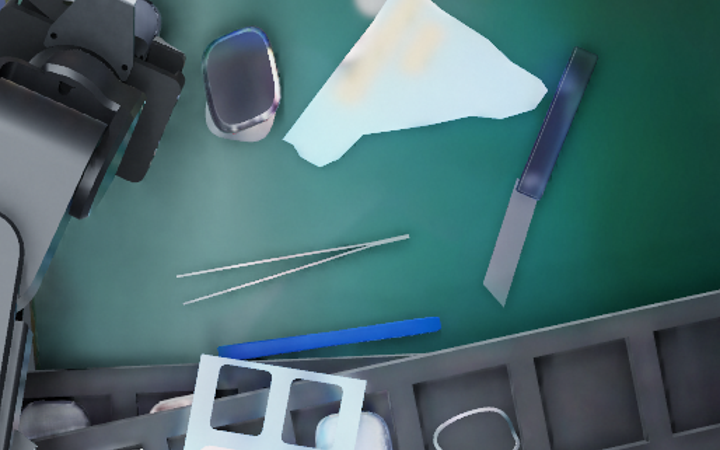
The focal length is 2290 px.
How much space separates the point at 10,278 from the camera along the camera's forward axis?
108.1 centimetres

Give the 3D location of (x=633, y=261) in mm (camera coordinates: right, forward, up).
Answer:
(160, 1337, -21)

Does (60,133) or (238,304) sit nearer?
(60,133)

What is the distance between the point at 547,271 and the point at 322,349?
139 mm

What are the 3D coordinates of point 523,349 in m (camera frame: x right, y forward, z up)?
(0.092, 1.291, -0.070)

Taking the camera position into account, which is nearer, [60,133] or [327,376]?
[60,133]

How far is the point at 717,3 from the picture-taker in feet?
4.394

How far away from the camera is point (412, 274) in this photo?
4.362ft

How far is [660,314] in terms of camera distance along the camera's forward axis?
129.7 centimetres

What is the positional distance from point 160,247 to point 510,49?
234 mm

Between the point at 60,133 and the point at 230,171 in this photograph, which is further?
the point at 230,171

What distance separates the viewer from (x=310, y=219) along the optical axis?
1.326m

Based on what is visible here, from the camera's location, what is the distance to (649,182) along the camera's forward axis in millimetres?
1337

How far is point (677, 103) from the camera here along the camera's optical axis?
1.338 m

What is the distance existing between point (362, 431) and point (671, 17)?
0.303 m

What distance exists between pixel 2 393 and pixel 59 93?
16.1 cm

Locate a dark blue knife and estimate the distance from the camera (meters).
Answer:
(530, 177), 1.328 meters

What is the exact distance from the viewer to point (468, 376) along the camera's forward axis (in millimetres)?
1306

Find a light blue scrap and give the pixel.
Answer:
(404,80)
